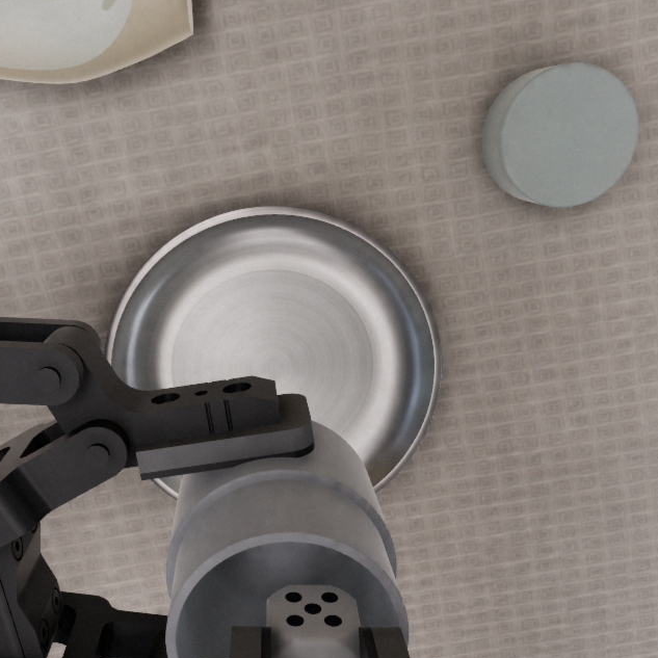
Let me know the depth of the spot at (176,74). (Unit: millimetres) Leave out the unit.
277

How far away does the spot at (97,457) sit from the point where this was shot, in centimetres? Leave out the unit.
14.6

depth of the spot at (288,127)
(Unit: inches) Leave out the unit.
11.3

